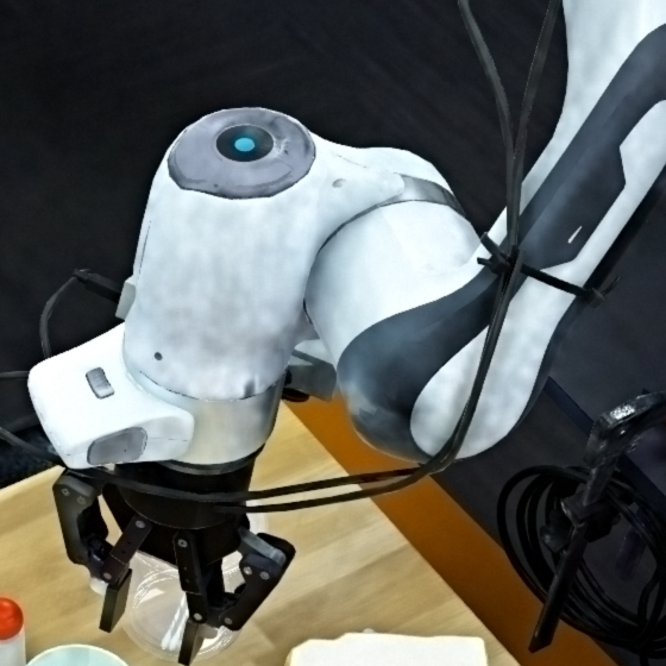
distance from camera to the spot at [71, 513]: 1.41 m.
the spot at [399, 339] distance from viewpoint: 1.21 m.
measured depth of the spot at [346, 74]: 3.25 m.
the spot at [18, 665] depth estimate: 1.57 m.
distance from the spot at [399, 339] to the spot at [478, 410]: 0.05 m.
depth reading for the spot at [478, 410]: 1.22 m.
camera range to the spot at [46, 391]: 1.30 m.
